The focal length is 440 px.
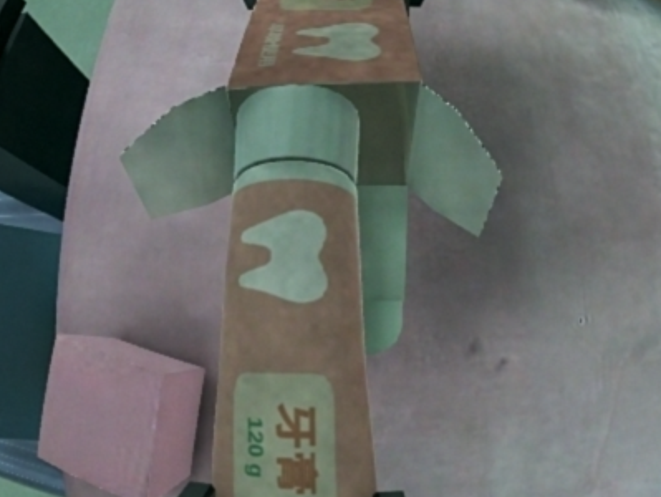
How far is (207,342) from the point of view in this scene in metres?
0.259

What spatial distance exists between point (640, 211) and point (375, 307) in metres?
0.244

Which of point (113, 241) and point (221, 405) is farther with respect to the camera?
point (113, 241)

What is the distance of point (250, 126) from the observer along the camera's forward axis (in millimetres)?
97

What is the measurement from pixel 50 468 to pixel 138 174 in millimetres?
731

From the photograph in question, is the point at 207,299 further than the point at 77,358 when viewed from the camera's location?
Yes

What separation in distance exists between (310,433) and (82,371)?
0.565ft

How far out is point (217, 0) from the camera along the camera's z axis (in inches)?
12.32

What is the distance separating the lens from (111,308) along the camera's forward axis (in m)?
0.266

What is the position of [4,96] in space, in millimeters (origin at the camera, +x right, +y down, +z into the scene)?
(-322, -143, 334)

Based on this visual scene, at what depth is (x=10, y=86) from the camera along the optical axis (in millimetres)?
341

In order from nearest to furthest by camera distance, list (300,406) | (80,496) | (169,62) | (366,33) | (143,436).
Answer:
(300,406), (366,33), (143,436), (80,496), (169,62)

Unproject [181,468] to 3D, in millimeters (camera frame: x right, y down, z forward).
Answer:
(-87, 127, 226)

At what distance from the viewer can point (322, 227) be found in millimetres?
89

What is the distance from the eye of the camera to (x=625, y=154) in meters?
0.266

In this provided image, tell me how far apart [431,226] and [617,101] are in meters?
0.185

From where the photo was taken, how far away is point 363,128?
0.138 m
